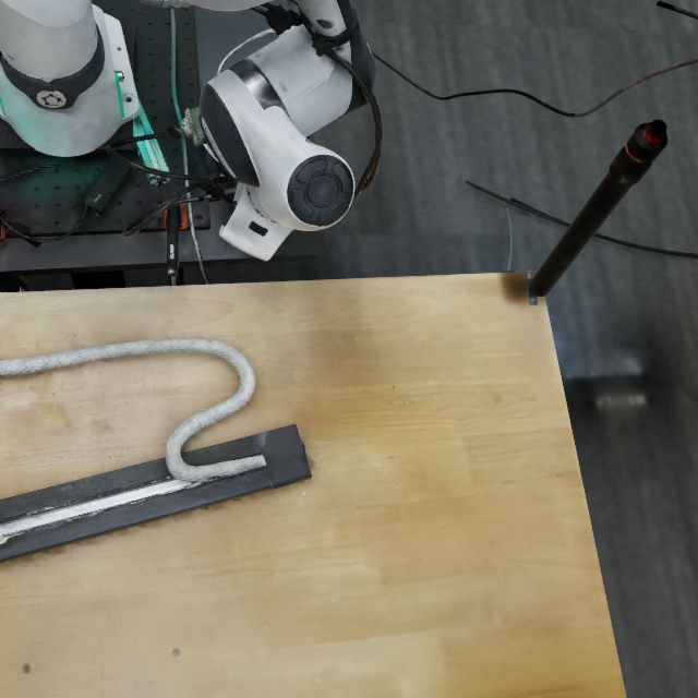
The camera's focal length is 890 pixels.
1. Say how much deeper pixel x=515, y=80 sits than the rope at x=181, y=436. Measure in m. Number only.
1.21
2. Say whether the black rectangular adapter at x=100, y=189 sits closer to the lens than pixel x=569, y=46 does. Answer yes or no.
Yes.
3. What depth would a depth sensor at the camera report for pixel x=579, y=184, in m? Number only.
2.17
4. Now determine: the black channel bar at x=37, y=520 or pixel x=167, y=35, which is farther from the camera?
pixel x=167, y=35
5. Give me the range from the camera to pixel x=512, y=159. Measure in m. Number only.
2.17
6. Camera-to-pixel x=351, y=404 range, in m? Number only.
1.12
7. Depth reading at pixel x=676, y=466, in m? Number only.
1.96
